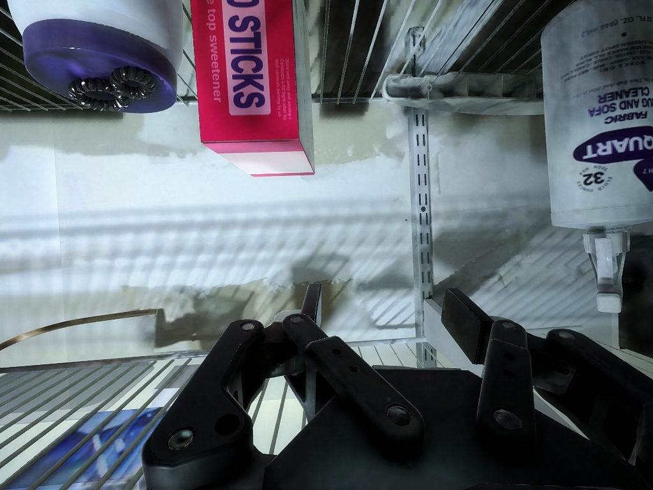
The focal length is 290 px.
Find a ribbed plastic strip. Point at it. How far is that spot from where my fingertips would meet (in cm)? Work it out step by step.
Where the fingertips would meet: at (380, 295), depth: about 16.8 cm
Ribbed plastic strip: at (473, 100), depth: about 38.8 cm
Ahead = object depth - fingertip depth = 38.8 - 16.8 = 22.0 cm
Right of the fingertips: about 16.6 cm
Down from the fingertips: about -22.3 cm
Total distance = sqrt(ahead^2 + right^2 + down^2) = sqrt(22.0^2 + 16.6^2 + (-22.3)^2) = 35.5 cm
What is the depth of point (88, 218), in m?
0.47
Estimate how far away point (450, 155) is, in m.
0.49
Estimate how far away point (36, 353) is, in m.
0.47
